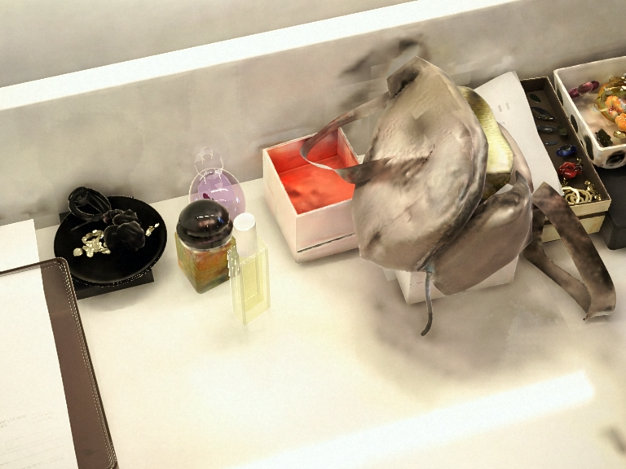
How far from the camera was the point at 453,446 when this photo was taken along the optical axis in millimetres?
879

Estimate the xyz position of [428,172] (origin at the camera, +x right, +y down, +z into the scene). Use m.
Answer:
(0.088, -0.047, 0.860)

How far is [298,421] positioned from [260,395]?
1.55 inches

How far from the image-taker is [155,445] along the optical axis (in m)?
0.886

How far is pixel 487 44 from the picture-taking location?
3.316 feet

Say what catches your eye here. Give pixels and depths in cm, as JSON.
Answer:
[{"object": "pale yellow bottle", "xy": [254, 303], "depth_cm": 94.2}, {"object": "grey bag", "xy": [446, 222], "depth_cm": 85.0}]

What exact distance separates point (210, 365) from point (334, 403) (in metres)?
0.108

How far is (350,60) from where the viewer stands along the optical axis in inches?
38.51

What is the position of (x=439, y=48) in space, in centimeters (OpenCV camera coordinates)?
(11.2, -16.4, 99.8)

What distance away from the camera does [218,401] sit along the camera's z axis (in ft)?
2.986

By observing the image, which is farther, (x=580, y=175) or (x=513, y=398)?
(x=580, y=175)

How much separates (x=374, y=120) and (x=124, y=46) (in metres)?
0.245

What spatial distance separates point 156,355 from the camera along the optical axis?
3.082 ft

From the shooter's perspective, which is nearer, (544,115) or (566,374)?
(566,374)

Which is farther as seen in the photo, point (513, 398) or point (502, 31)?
point (502, 31)

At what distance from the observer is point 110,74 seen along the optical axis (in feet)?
3.058

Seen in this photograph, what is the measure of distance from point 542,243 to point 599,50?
20.0cm

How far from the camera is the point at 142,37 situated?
928 millimetres
